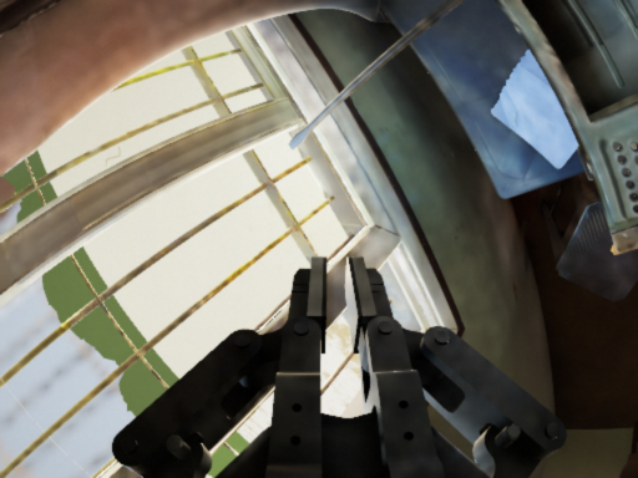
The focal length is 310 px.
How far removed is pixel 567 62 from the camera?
0.090 meters

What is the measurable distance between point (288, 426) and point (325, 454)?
0.040ft

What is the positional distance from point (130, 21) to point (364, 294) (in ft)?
0.992

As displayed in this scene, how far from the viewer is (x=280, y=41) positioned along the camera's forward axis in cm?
47.5

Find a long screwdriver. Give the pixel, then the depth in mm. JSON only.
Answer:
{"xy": [416, 30], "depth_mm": 112}

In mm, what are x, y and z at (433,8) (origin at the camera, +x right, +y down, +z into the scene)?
(207, -419, 432)

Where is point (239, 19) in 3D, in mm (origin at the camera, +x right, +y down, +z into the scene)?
(-93, -258, 295)

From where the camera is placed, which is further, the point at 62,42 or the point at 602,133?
the point at 62,42

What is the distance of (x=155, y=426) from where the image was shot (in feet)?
0.214

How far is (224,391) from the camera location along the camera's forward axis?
8.0cm

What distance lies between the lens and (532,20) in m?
0.081

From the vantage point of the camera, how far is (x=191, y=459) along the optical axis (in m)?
0.065

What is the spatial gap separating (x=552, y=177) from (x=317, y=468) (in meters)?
0.624

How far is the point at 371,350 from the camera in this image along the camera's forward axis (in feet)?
0.295

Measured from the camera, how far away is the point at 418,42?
19.33 inches

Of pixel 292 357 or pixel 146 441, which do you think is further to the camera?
pixel 292 357

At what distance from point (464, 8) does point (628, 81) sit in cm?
48.5

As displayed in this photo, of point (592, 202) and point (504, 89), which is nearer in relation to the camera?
point (504, 89)
